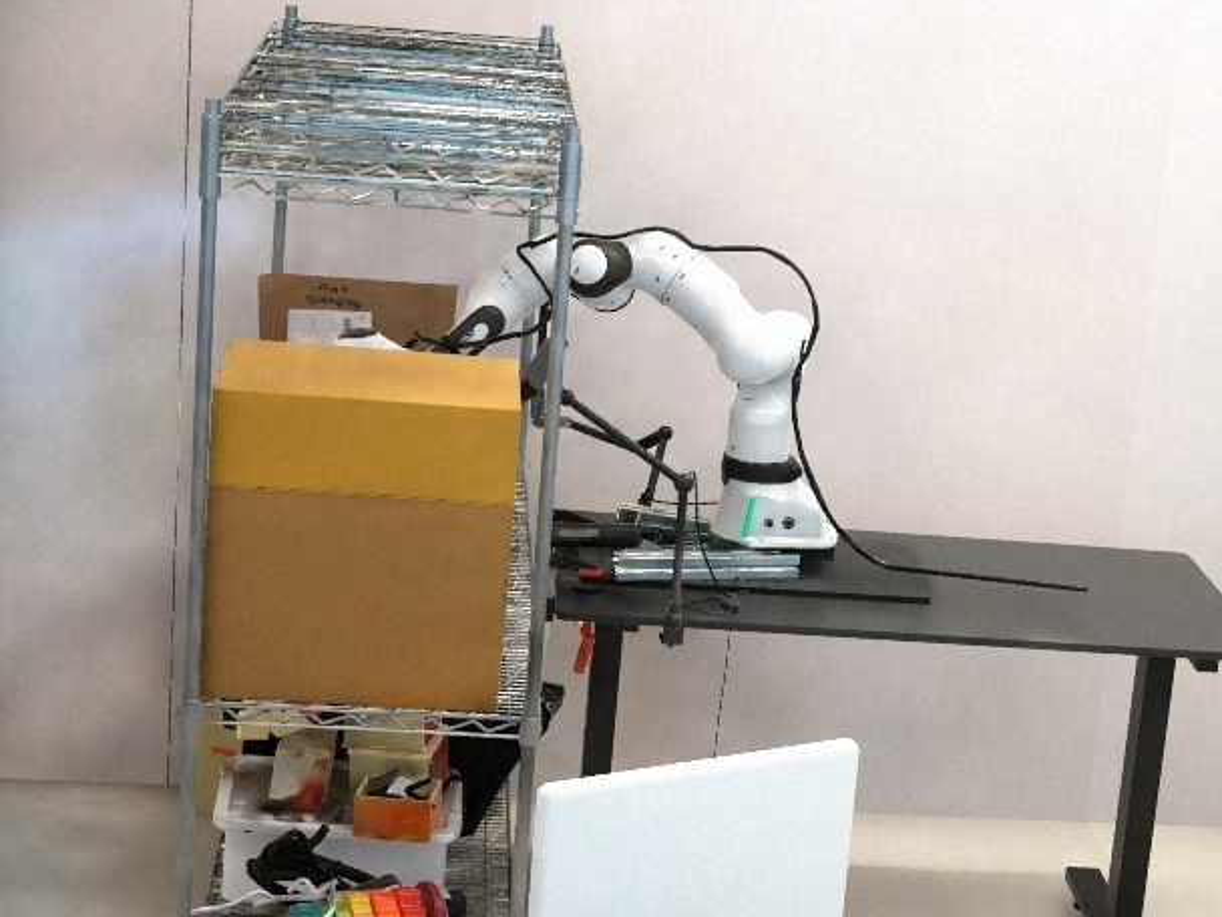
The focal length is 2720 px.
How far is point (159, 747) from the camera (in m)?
5.490
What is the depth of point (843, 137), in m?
5.375
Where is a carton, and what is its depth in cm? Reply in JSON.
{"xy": [445, 445], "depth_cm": 399.0}
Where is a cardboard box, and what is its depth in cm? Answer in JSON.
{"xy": [276, 608], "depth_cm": 401.8}
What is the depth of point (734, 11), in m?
5.297
